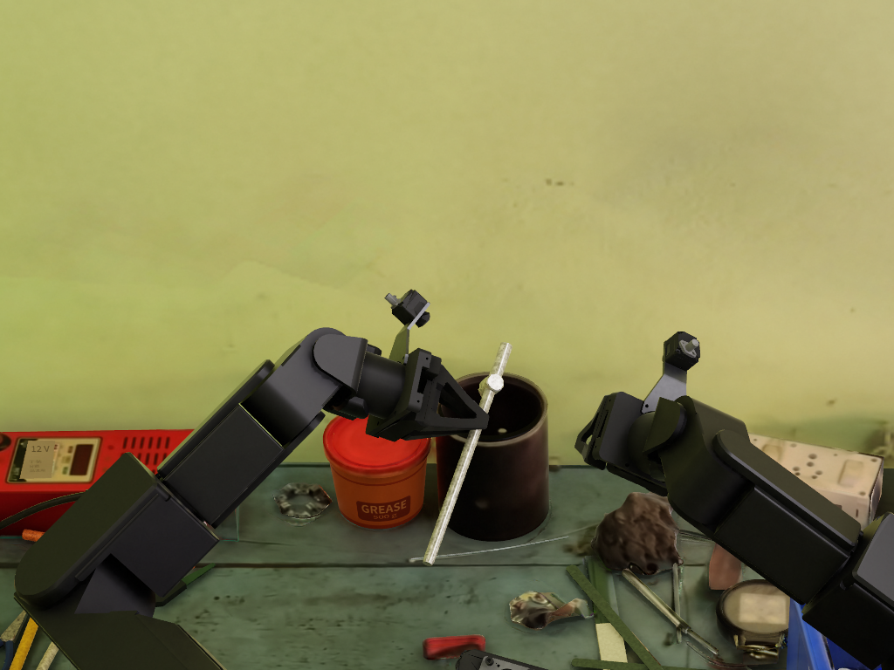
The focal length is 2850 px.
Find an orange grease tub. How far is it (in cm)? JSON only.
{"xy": [357, 502], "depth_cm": 310.7}
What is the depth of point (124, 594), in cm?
266.3
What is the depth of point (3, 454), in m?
3.16
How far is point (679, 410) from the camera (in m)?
2.48
